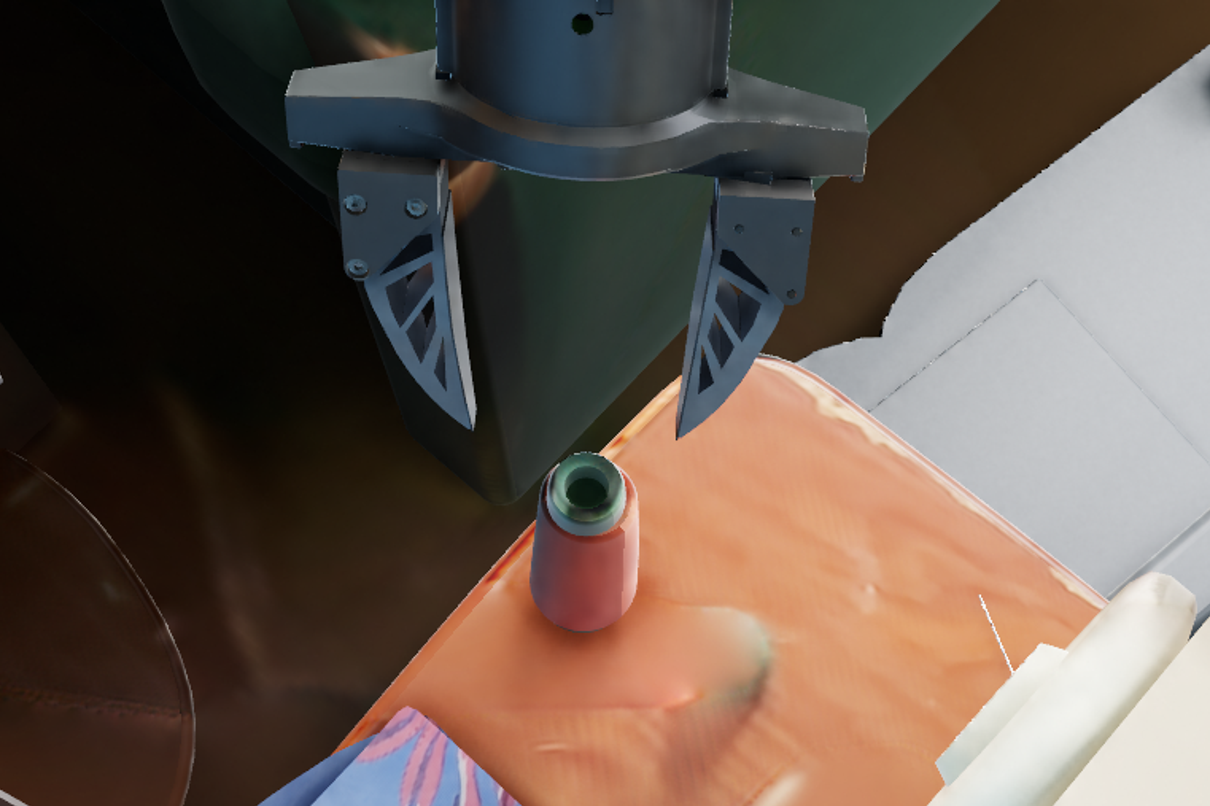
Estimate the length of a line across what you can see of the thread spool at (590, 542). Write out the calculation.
Physical span ≈ 3.2 cm
Edge pixels: (534, 539), (638, 546)
Apparent span = √((638 − 534)² + (546 − 539)²) = 104 px
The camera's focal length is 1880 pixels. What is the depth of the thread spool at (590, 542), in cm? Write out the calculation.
Depth = focal length × physical span ÷ apparent span = 1880 × 3.2 ÷ 104 = 57.8 cm
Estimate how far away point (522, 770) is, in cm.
64.1
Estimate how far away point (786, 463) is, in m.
0.680
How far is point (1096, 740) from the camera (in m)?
0.404
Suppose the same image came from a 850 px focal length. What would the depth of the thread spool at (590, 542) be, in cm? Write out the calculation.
Depth = focal length × physical span ÷ apparent span = 850 × 3.2 ÷ 104 = 26.2 cm
